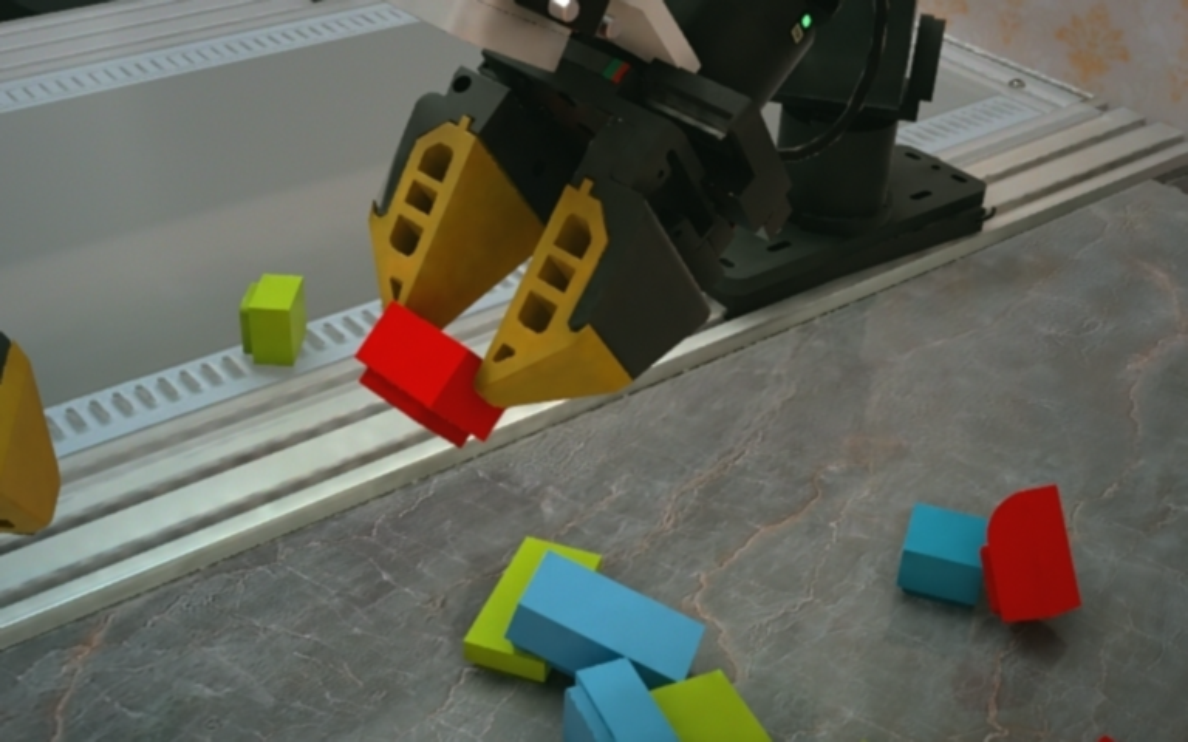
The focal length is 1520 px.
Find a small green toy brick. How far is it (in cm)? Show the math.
Position in the image: (271, 333)
Edge pixels: (273, 275), (273, 364)
Span in the image = 364 - 275 = 89 px
Physical span ≈ 4.3 cm
Depth = focal length · physical span / span in the image = 1520 · 4.3 / 89 = 73.4 cm
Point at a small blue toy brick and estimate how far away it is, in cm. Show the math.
Position in the image: (955, 547)
Edge pixels: (934, 601), (955, 511)
Span in the image = √((955 - 934)² + (601 - 511)²) = 92 px
Physical span ≈ 3.7 cm
Depth = focal length · physical span / span in the image = 1520 · 3.7 / 92 = 61.1 cm
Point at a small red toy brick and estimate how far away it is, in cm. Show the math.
Position in the image: (436, 401)
Edge pixels: (368, 335), (497, 422)
Span in the image = √((497 - 368)² + (422 - 335)²) = 156 px
Physical span ≈ 4.4 cm
Depth = focal length · physical span / span in the image = 1520 · 4.4 / 156 = 42.9 cm
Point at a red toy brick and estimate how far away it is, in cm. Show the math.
Position in the image: (1035, 547)
Edge pixels: (1013, 494), (1038, 617)
Span in the image = √((1038 - 1013)² + (617 - 494)²) = 126 px
Physical span ≈ 4.6 cm
Depth = focal length · physical span / span in the image = 1520 · 4.6 / 126 = 55.5 cm
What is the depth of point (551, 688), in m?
0.551
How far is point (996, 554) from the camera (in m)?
0.573
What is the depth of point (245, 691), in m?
0.543
